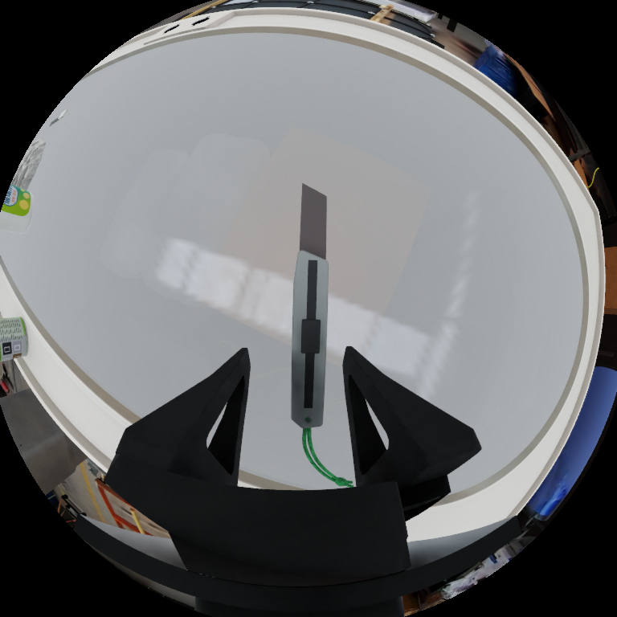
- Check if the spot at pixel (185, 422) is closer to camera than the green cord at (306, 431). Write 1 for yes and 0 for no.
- 1
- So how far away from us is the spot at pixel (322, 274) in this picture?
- 141 mm.
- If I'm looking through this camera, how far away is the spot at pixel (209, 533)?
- 25 mm.
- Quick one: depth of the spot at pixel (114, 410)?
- 137 mm.
